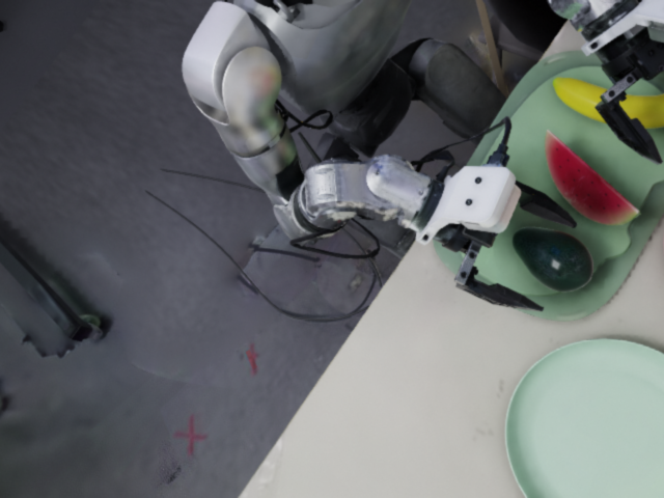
the red watermelon slice at column 614, row 211 range from camera (feet):
2
the spot at pixel column 80, row 275 observed depth (feet):
6
nearest pick (the spot at pixel column 314, row 269, the dark green avocado at column 547, row 264):
dark green avocado at column 547, row 264
shallower of the spot at pixel column 53, row 229 and the spot at pixel column 584, row 177:
spot at pixel column 584, row 177
